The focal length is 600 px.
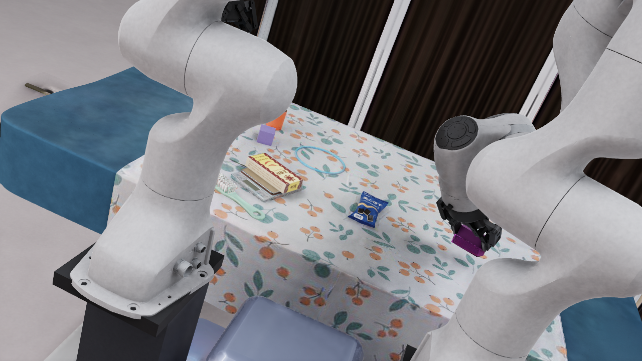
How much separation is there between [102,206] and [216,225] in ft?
0.846

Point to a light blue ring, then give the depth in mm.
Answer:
(314, 147), 1528 mm

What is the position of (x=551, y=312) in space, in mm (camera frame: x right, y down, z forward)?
(285, 163, 739)

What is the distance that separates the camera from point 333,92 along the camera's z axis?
2.150 m

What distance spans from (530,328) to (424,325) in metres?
0.365

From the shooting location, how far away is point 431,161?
5.621ft

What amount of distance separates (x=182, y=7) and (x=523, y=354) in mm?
622

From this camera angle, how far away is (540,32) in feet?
5.784

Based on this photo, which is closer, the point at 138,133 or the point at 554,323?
the point at 554,323

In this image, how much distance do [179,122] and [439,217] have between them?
78.2 centimetres

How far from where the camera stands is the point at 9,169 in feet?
4.073

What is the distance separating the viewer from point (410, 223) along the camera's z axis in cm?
134.7

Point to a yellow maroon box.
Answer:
(259, 165)

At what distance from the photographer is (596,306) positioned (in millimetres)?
1299

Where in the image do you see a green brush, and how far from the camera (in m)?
(222,181), 1.206 m

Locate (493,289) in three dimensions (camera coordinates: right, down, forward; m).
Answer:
(0.218, 0.137, 0.757)

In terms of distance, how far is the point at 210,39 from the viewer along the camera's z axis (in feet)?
2.484

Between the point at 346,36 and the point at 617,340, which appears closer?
the point at 617,340

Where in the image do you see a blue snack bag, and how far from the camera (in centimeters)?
[369,208], 129.1 centimeters

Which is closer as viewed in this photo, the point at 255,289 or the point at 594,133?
the point at 594,133

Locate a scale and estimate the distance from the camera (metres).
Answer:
(252, 187), 1.243 metres

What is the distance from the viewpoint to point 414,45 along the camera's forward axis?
1.967 metres
